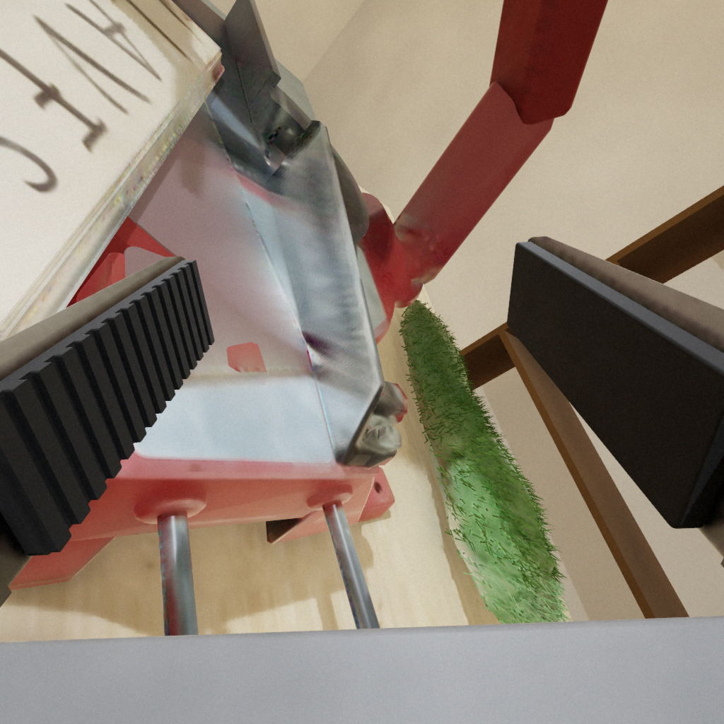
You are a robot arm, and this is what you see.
Please tell me the depth of the spot at pixel (157, 721) as seen from the camera. A rough figure will do.
Roughly 0.02 m.
Please tell me the depth of the spot at pixel (510, 614) as seen from the camera. A rough figure will do.
Roughly 0.29 m.
Please tell me the depth of the spot at pixel (23, 226) as seen from the camera. A rough figure will do.
Roughly 0.12 m.
Please tell me the depth of the spot at pixel (203, 285) as seen from the camera. A rough figure will do.
Roughly 0.18 m.
Please tell me the depth of the spot at pixel (326, 495) as seen from the camera. A rough figure will do.
Roughly 0.20 m.
Please tell me the depth of the spot at pixel (143, 131) as seen from the camera. A rough figure will do.
Roughly 0.18 m.
Can you tell if the spot at pixel (83, 247) is more than 0.3 m away from the camera?
No.
